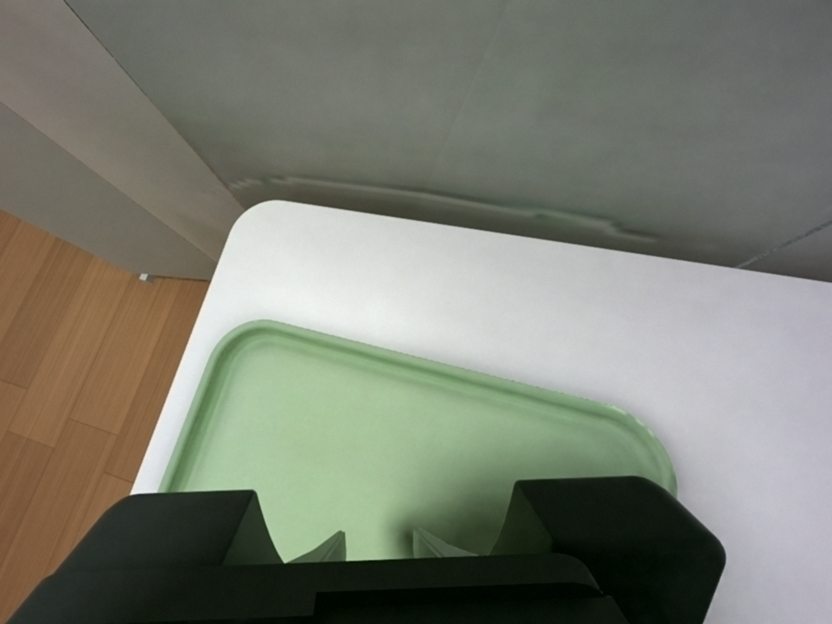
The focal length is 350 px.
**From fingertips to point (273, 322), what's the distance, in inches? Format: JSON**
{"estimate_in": 5.2}

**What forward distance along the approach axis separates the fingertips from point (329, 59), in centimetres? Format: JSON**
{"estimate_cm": 9.7}

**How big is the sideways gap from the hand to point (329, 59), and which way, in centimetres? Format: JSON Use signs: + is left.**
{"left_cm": 2.2}

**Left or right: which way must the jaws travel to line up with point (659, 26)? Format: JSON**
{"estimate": "right"}

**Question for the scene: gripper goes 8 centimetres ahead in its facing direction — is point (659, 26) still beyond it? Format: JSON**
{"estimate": false}

